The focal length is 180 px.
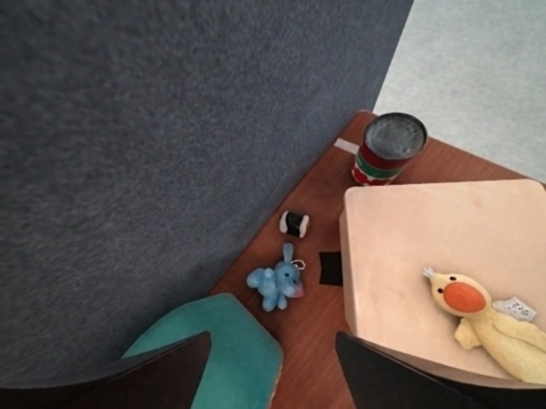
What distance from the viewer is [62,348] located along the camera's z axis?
13.0 centimetres

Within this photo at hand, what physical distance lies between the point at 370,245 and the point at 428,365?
116 millimetres

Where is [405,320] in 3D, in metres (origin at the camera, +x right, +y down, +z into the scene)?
(0.101, 0.089, 0.136)

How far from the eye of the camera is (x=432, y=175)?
25.4 centimetres

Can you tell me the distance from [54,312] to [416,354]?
0.241 metres

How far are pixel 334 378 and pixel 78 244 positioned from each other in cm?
28.3

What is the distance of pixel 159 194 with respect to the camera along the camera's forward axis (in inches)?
4.55

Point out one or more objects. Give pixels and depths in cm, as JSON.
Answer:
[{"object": "yellow stuffed duck", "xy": [498, 331], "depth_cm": 10.7}, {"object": "blue stuffed animal", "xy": [277, 284], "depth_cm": 22.6}]

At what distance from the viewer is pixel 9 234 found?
74mm

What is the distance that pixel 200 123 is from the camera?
108 millimetres

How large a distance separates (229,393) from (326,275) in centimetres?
16.5

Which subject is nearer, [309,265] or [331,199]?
[309,265]

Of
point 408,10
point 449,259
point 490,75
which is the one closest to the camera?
point 449,259

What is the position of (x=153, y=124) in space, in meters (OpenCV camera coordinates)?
(-0.060, -0.040, 0.090)

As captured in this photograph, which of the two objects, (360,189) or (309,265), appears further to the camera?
(309,265)

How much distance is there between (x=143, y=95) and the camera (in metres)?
0.080

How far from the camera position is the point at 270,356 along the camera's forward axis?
0.181m

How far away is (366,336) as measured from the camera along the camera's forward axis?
139mm
